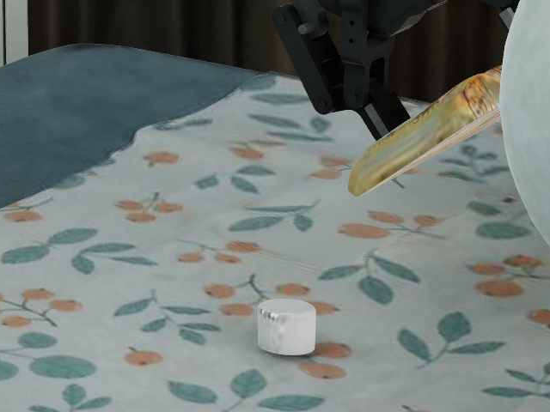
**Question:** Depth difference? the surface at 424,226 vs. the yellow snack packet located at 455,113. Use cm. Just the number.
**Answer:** 41

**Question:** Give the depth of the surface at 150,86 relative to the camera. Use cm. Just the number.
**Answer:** 176

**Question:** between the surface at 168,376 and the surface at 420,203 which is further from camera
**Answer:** surface at 420,203

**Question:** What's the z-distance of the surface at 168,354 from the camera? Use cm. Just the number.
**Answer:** 128

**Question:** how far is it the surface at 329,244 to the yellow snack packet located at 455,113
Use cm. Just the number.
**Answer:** 38

